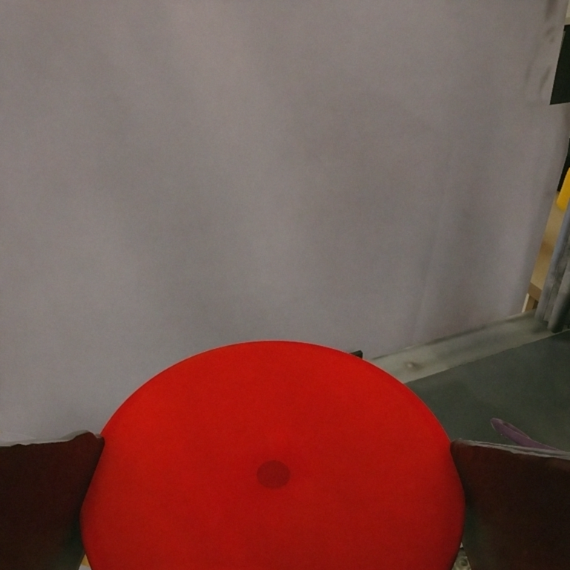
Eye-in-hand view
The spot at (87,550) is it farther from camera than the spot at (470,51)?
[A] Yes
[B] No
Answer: [B] No
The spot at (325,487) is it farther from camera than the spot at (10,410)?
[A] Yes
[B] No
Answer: [B] No
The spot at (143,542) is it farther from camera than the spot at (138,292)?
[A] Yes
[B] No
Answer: [B] No
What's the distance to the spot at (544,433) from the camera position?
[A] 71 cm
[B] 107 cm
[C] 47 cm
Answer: [C] 47 cm
